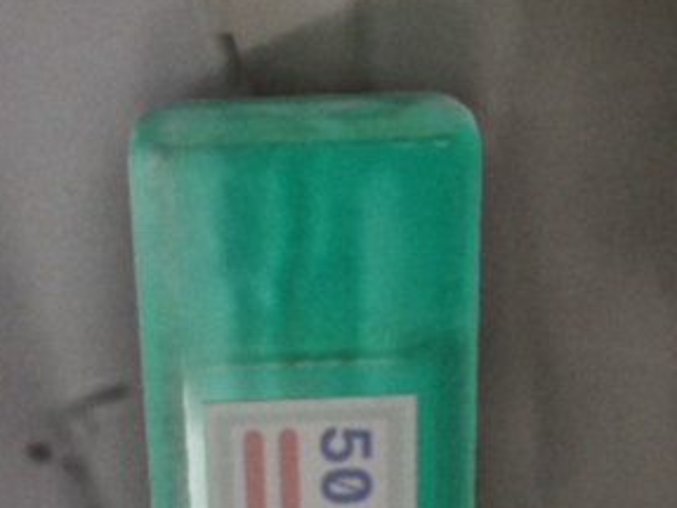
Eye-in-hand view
- measured distance the green lighter at (310, 504) to the surface at (156, 12): 0.038 m
- the green lighter at (310, 504) depth (from camera): 0.136 m
- the surface at (482, 287) ↔ the surface at (416, 218) distance: 0.017 m
